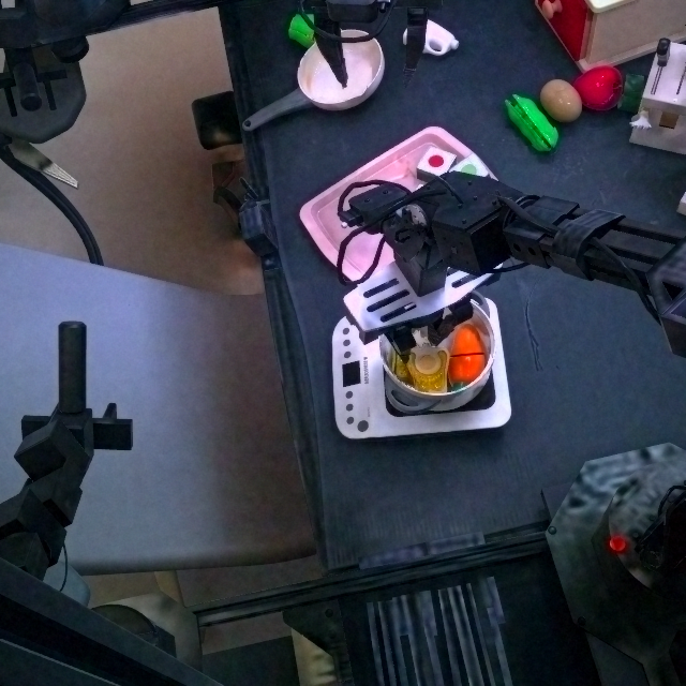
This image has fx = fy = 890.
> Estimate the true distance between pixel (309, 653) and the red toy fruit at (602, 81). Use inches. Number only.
30.2
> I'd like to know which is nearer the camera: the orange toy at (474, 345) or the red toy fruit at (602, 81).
orange toy
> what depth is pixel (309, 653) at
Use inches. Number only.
41.5
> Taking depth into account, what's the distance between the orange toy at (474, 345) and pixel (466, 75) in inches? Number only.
17.4
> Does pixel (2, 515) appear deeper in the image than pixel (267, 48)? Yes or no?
no
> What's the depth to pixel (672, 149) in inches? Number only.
42.2
